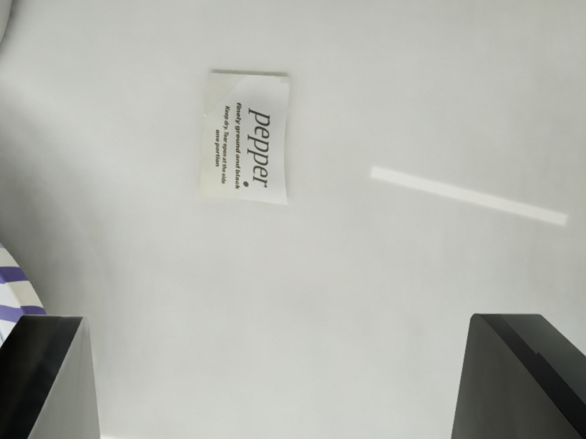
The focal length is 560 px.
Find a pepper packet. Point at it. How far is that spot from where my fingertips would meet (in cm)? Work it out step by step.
Where the fingertips would meet: pixel (277, 369), depth: about 7.3 cm
Pepper packet: pixel (245, 113), depth: about 17.2 cm
Forward = object depth - fingertip depth = 17.2 - 7.3 = 9.9 cm
Right of the fingertips: about -0.1 cm
Down from the fingertips: about -5.0 cm
Total distance = sqrt(forward^2 + right^2 + down^2) = sqrt(9.9^2 + (-0.1)^2 + (-5.0)^2) = 11.1 cm
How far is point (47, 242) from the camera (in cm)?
18.1
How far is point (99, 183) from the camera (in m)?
0.177
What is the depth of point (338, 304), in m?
0.185
